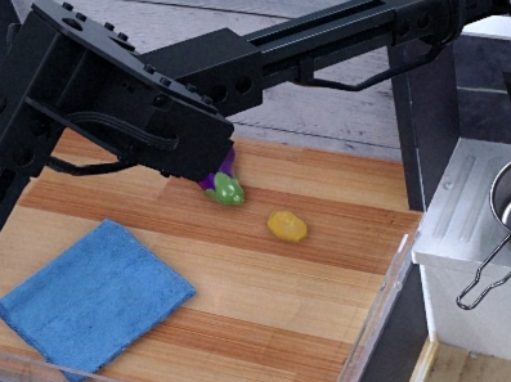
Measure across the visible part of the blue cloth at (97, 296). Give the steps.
Actual span ≈ 10.4 cm
Edge pixels: (34, 347), (152, 253)
Span in the image = sqrt((152 - 34)^2 + (347 - 253)^2) = 151 px
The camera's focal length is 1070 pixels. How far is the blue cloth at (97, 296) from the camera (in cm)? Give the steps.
Distance = focal length * actual span / span in the image = 1070 * 10.4 / 151 = 73.7 cm
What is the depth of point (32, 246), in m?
0.788
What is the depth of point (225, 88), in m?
0.481
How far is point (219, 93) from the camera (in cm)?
47.9
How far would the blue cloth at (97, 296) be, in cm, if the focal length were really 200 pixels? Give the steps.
Distance = focal length * actual span / span in the image = 200 * 10.4 / 151 = 13.8 cm
